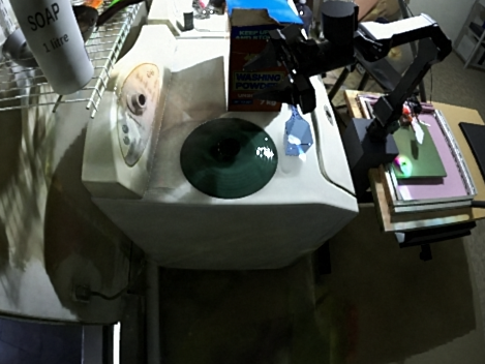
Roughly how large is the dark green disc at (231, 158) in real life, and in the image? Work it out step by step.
Real size ≈ 24.2 cm
Endpoints: (180, 158), (277, 158)
Size in pixels = 277 - 180 = 97 px
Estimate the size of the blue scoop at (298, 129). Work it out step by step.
Real size ≈ 11.2 cm
Endpoints: (298, 111), (298, 155)
Size in pixels = 155 - 111 = 44 px
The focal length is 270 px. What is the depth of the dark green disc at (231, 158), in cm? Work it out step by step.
Distance = focal length * real size / size in pixels = 270 * 24.2 / 97 = 67.4 cm
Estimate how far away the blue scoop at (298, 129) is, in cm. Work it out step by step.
Distance = focal length * real size / size in pixels = 270 * 11.2 / 44 = 68.7 cm
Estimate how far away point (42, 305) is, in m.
0.54
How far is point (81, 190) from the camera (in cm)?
87.8
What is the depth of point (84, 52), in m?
0.34
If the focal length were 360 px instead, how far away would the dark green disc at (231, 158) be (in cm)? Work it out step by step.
Distance = focal length * real size / size in pixels = 360 * 24.2 / 97 = 89.8 cm
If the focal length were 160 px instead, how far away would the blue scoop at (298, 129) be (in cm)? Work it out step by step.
Distance = focal length * real size / size in pixels = 160 * 11.2 / 44 = 40.7 cm
